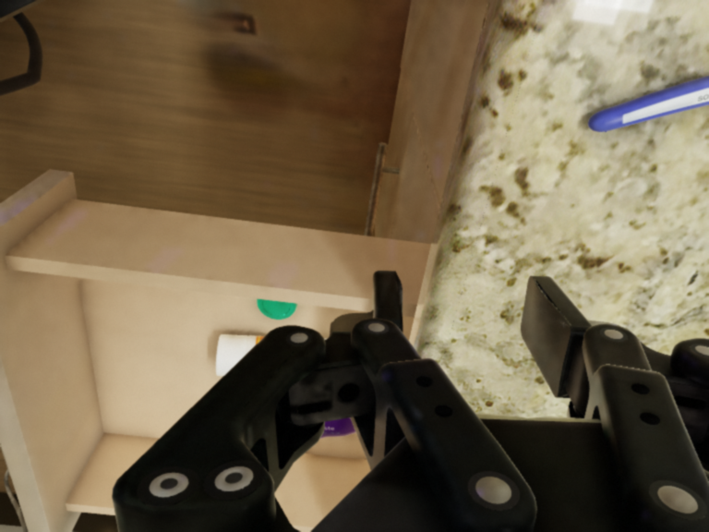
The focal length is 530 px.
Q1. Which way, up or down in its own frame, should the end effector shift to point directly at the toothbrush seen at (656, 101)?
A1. up

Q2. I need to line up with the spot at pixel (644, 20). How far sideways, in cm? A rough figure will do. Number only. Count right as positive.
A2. 7

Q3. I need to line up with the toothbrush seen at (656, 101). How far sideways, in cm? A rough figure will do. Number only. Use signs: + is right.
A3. 7

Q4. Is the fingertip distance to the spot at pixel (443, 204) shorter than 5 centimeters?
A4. Nope.

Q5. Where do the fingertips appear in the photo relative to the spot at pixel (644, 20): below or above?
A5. Below.

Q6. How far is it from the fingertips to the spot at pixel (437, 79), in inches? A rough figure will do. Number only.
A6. 15

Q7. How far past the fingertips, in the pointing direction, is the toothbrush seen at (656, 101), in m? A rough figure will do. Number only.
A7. 0.04

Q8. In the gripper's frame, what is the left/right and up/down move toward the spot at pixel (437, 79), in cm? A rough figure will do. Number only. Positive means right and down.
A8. [4, -5]

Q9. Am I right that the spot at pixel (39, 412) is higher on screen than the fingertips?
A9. Nope.

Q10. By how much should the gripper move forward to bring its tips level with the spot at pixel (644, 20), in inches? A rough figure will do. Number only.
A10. 2

